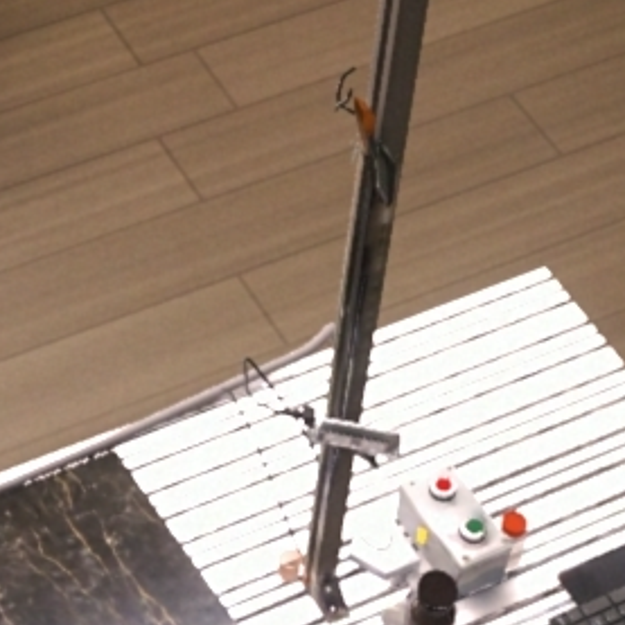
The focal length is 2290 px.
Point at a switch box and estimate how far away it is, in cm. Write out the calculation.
Pixel: (447, 524)
Edge pixels: (413, 476), (491, 584)
Size in the image = sqrt((491 - 413)**2 + (584 - 476)**2) = 133 px
True size ~ 15.0 cm
Distance from the camera = focal length * true size / size in the image = 2290 * 15.0 / 133 = 258.3 cm
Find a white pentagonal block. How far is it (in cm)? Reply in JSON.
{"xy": [389, 560], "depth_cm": 258.1}
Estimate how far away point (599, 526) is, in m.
2.64
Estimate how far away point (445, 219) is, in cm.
397.2
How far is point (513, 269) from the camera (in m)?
3.90
